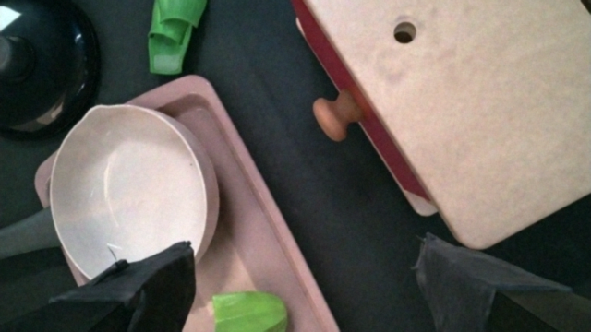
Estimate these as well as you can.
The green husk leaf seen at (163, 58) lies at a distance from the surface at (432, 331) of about 24.9 cm.
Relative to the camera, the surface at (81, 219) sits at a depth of 25.0 cm.
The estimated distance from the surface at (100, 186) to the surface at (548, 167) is 25.9 cm.
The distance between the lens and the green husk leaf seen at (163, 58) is 24.8 cm.
